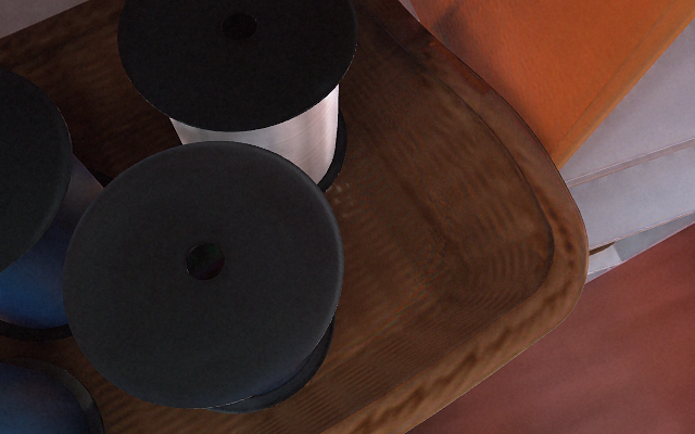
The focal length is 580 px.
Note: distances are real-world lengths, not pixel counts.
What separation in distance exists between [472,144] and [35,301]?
0.20 metres

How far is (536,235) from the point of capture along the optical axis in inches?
10.04

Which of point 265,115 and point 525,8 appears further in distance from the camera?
point 525,8

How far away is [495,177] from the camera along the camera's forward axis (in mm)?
268

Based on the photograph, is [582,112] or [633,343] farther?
[633,343]

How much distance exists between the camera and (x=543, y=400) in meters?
1.17

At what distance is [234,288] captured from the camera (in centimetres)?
18.9

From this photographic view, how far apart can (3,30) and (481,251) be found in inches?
11.78

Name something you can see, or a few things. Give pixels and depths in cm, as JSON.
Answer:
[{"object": "blue spool", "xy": [146, 310], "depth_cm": 18.6}]

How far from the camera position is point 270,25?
0.22 meters

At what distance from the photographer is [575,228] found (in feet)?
0.79

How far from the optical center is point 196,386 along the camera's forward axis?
0.18 metres

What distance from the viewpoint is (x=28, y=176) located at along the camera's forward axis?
200 millimetres

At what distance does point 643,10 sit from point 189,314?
0.17m

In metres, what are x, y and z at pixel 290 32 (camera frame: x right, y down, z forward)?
(-0.022, -0.072, 0.224)

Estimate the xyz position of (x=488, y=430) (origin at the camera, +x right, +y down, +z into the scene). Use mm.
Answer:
(277, 421, 1142)

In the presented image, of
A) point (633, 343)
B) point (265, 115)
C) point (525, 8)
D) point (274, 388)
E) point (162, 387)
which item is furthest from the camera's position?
point (633, 343)

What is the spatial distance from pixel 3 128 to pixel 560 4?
206mm
